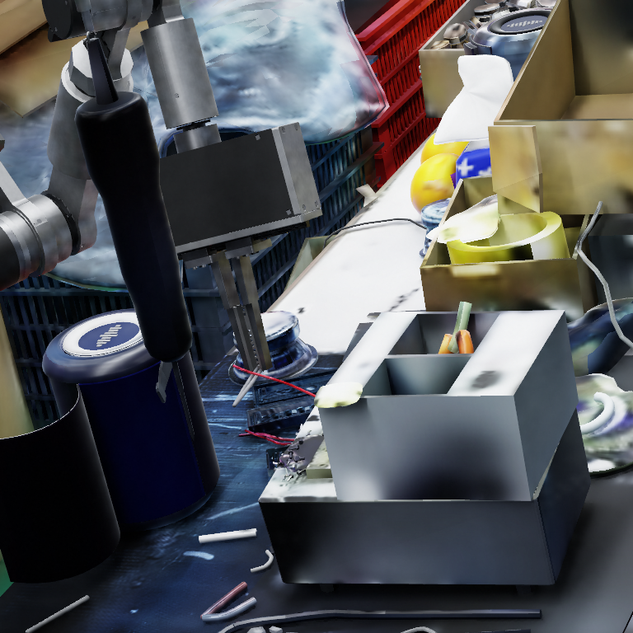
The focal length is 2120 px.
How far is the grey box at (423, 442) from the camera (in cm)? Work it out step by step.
Physical size ≈ 20.4 cm
Edges: (422, 311), (425, 584)
Size in the image = sqrt((425 - 422)^2 + (584 - 311)^2) = 273 px
Distance from the camera = focal length * physical size / size in the image = 2120 * 20.4 / 273 = 158.4 cm
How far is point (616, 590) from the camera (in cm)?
145.3
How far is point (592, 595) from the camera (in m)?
1.453
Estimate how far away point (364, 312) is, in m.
1.967
